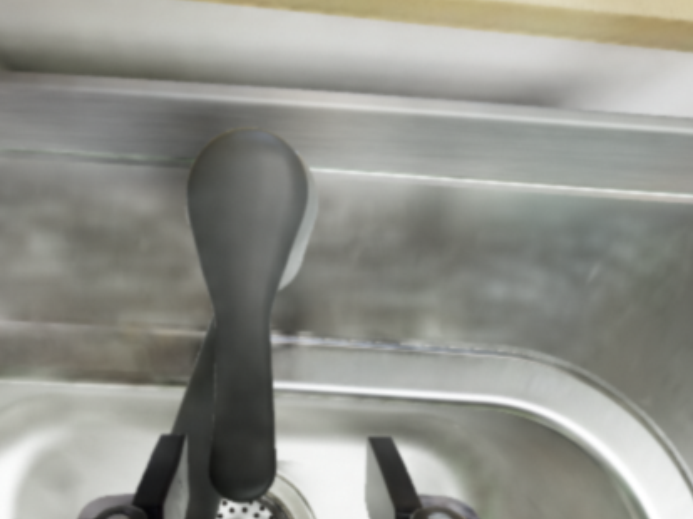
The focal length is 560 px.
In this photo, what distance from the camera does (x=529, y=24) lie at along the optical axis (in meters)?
0.33

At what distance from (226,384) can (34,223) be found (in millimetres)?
168

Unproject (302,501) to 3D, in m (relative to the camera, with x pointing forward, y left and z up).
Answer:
(0.394, 0.033, -0.174)

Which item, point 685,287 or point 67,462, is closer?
point 685,287

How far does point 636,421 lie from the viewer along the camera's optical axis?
0.933 ft

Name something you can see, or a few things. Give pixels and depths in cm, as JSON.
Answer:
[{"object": "tap lever", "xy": [233, 250], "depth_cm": 16.5}]

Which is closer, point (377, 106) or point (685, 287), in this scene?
point (377, 106)

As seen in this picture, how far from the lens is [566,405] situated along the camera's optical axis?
0.28 m

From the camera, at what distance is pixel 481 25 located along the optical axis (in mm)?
330

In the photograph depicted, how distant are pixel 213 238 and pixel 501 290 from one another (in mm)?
170

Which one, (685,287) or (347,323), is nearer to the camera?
(347,323)

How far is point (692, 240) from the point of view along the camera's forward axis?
1.015 ft

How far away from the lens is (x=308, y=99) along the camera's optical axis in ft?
0.73

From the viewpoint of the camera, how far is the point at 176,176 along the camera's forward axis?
10.82 inches

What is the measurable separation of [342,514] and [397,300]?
0.20 m

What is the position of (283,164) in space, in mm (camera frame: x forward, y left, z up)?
(175, 20, 29)

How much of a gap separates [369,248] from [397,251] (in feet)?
0.05

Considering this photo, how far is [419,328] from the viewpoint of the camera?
0.28 m
